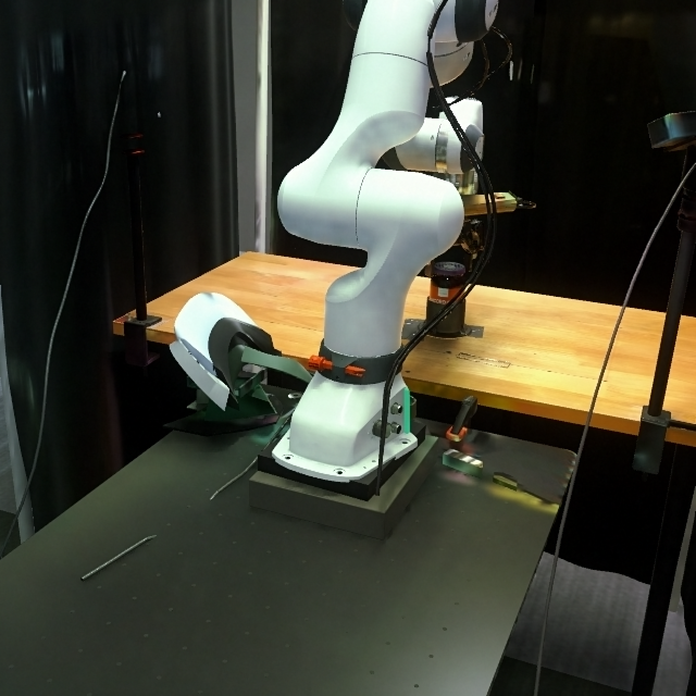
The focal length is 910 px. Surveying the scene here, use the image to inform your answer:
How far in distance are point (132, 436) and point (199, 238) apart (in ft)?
1.687

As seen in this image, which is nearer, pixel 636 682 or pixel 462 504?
pixel 462 504

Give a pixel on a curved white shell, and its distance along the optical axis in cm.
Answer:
(218, 328), 142.1 cm

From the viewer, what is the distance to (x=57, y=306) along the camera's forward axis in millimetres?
1725

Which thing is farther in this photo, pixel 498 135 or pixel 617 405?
pixel 498 135

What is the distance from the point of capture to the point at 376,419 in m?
1.251

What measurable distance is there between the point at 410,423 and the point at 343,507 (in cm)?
21.4

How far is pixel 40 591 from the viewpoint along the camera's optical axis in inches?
42.58

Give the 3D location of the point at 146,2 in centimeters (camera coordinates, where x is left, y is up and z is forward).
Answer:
(41.3, 70.6, 186.5)

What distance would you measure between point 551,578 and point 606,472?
1.388 meters

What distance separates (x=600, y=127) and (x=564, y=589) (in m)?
1.232

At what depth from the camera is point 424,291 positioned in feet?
6.949

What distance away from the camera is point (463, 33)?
4.163 ft

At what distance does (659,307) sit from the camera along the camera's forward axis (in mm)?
2283

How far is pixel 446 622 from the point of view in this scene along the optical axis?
3.441 feet

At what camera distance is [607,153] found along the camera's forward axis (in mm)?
2218

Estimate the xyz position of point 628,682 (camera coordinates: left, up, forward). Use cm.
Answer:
(-66.7, -79.6, 217.3)

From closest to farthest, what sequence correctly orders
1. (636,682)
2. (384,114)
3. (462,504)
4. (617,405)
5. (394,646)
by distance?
(394,646)
(384,114)
(462,504)
(617,405)
(636,682)
